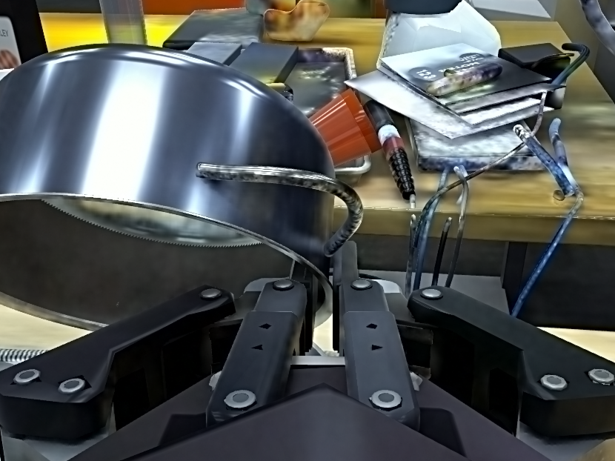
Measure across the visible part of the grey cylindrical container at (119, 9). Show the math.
Physical span ≈ 6.3 cm
Edge pixels: (101, 12), (142, 7)
Span in pixels = √((142 - 101)² + (12 - 7)²) = 41 px
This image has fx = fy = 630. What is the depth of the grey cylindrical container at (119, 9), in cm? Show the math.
Distance = focal length × physical span / span in pixels = 630 × 6.3 / 41 = 96.8 cm
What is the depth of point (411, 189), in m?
0.651
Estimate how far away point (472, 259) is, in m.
1.795
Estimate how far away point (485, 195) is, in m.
0.668
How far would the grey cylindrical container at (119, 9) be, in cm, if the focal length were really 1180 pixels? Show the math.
Distance = focal length × physical span / span in pixels = 1180 × 6.3 / 41 = 181.3 cm
